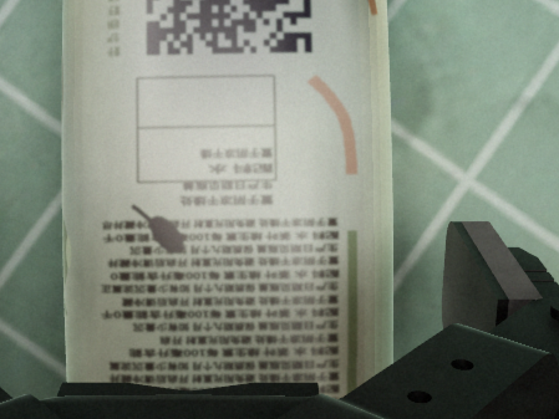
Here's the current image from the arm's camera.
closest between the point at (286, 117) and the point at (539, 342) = point at (539, 342)
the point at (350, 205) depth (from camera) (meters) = 0.17
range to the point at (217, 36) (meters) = 0.16
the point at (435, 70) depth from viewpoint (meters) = 0.22
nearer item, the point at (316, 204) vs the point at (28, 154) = point at (316, 204)
